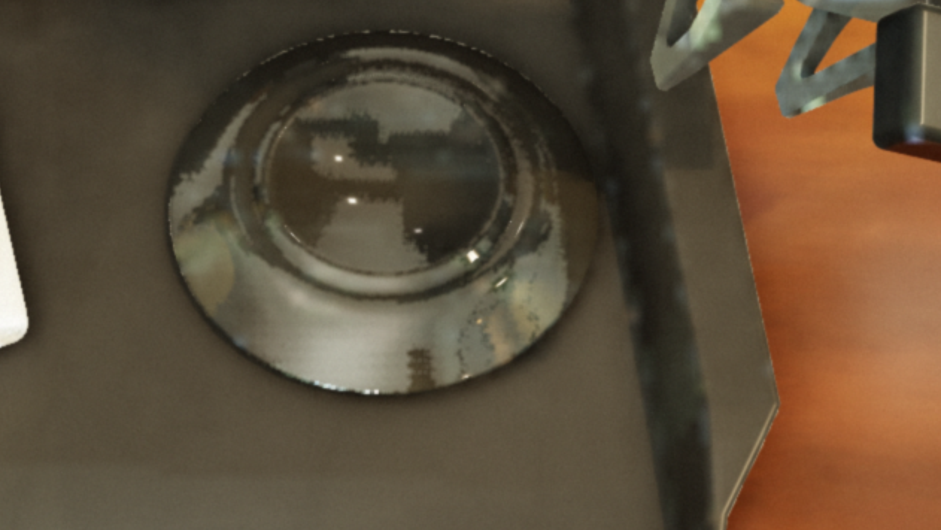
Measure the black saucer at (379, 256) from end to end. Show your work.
Real span ≈ 15.3 cm
Opposite edges: (170, 212), (598, 212)
Span in the image = 598 − 170 = 428 px
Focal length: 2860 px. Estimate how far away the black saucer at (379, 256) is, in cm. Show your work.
Distance = focal length × real span / span in the image = 2860 × 15.3 / 428 = 102.2 cm
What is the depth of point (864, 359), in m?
1.004
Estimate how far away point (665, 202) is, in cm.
100.9
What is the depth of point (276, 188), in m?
1.015
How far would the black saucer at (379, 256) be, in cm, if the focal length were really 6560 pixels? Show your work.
Distance = focal length × real span / span in the image = 6560 × 15.3 / 428 = 234.5 cm
